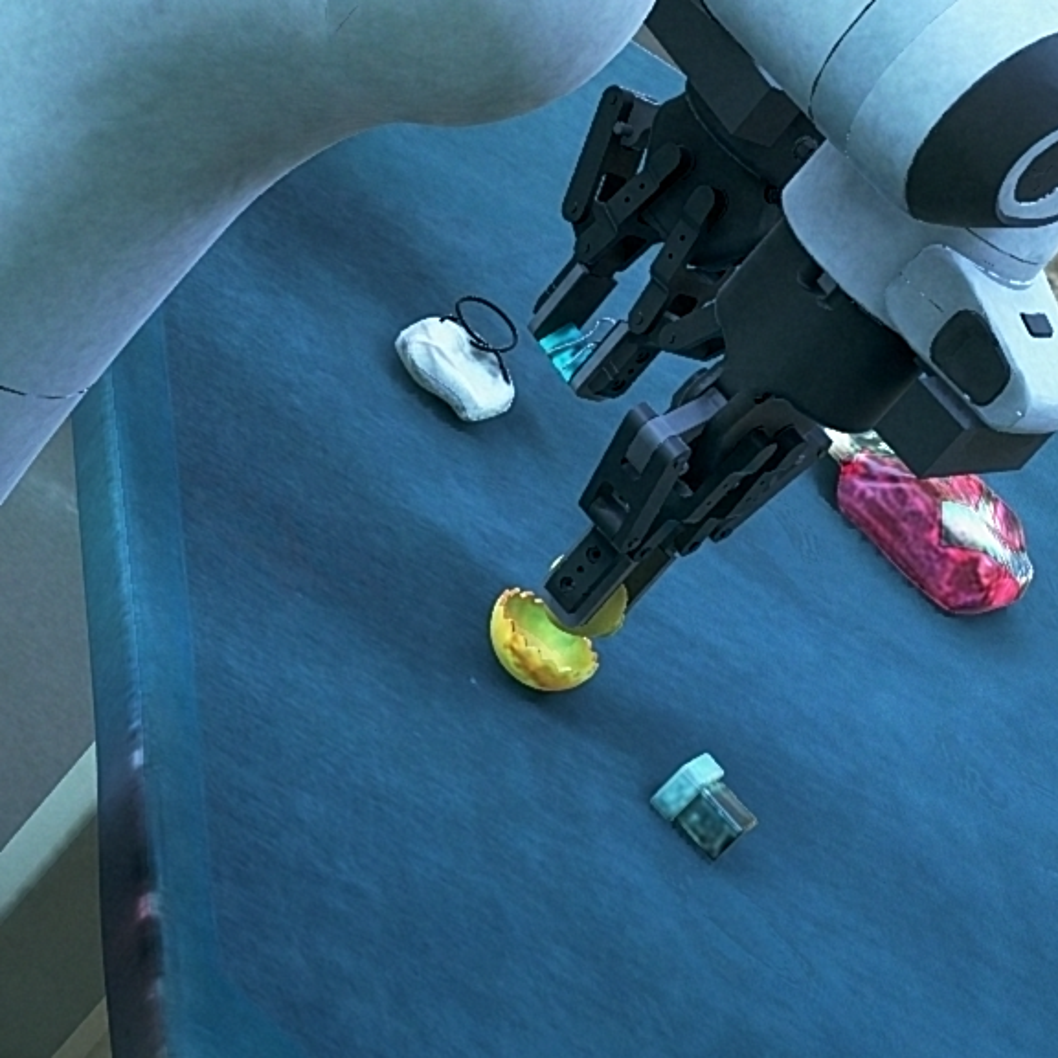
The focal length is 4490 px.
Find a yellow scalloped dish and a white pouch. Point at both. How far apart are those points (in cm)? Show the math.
Yellow scalloped dish: at (517, 643), depth ~ 166.2 cm
White pouch: at (461, 377), depth ~ 180.9 cm
Offset across the image ~ 10.7 cm
Depth offset = 180.9 - 166.2 = 14.7 cm
Total distance = sqrt(offset across the image**2 + depth offset**2) = sqrt(10.7**2 + 14.7**2) = 18.2 cm
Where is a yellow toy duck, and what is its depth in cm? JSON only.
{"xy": [603, 629], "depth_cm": 166.3}
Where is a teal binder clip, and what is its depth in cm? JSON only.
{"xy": [566, 344], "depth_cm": 185.8}
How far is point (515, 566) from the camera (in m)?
1.756
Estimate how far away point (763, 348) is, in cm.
158.9
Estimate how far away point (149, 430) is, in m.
1.633
